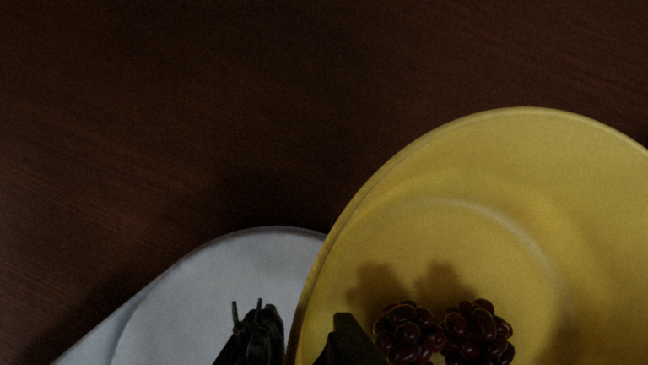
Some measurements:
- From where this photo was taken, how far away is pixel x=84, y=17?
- 0.268 m
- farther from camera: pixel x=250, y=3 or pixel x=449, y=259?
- pixel x=250, y=3
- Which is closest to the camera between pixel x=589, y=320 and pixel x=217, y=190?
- pixel x=589, y=320
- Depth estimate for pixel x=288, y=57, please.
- 0.269 m
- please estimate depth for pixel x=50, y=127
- 0.254 m
